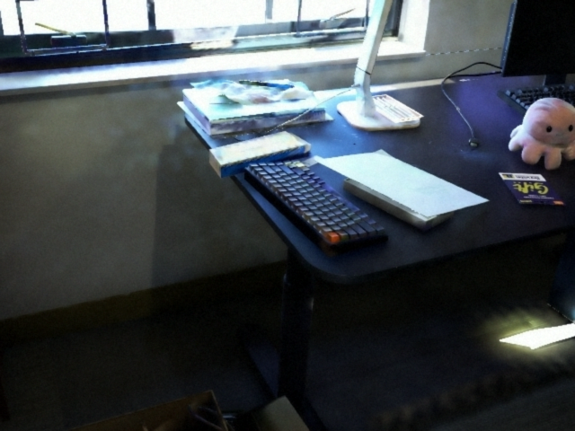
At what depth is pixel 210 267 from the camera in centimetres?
208.7

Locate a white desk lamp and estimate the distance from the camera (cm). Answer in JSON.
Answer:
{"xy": [362, 107], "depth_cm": 161.1}

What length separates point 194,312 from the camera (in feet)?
6.877

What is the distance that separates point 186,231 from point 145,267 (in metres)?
0.163

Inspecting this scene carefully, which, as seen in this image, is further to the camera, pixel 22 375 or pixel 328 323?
pixel 328 323

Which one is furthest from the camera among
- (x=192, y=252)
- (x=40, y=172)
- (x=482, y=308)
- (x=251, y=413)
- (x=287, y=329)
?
(x=482, y=308)

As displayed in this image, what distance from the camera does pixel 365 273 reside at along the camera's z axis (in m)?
1.057

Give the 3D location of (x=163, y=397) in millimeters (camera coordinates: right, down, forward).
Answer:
(-335, 490, 1777)

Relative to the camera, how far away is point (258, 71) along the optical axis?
1.813m

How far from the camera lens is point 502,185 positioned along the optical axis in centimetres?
135.5

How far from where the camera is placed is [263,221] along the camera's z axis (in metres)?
2.087

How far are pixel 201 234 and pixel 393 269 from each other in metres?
1.033

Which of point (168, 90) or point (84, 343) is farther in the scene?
point (84, 343)

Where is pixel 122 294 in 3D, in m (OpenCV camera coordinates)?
(-0.499, 0.238, 1.999)

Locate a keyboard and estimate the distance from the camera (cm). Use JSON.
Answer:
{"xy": [311, 211], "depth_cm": 116.0}

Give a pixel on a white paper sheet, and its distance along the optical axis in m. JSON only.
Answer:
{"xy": [418, 194], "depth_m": 1.243}

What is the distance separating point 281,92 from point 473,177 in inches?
20.42

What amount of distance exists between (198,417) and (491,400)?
2.956 feet

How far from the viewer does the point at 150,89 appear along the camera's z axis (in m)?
1.730

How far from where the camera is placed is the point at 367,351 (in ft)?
6.480
